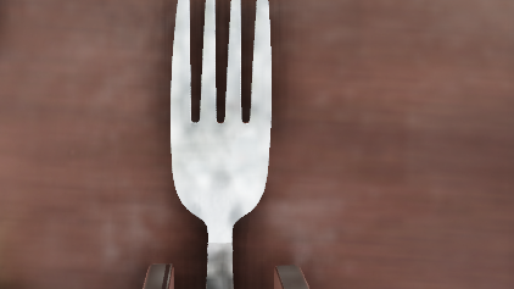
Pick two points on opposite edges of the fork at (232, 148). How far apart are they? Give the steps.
True span ≈ 2.6 cm
Opposite edges: (171, 148), (268, 148)
Span in the image = 268 - 171 = 97 px
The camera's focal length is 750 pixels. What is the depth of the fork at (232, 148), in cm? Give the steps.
Distance = focal length × true span / span in the image = 750 × 2.6 / 97 = 20.1 cm
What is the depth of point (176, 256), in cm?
21.0
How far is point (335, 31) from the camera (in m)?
0.198
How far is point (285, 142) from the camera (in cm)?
20.3
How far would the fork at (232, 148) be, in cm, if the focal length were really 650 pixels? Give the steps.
Distance = focal length × true span / span in the image = 650 × 2.6 / 97 = 17.4 cm
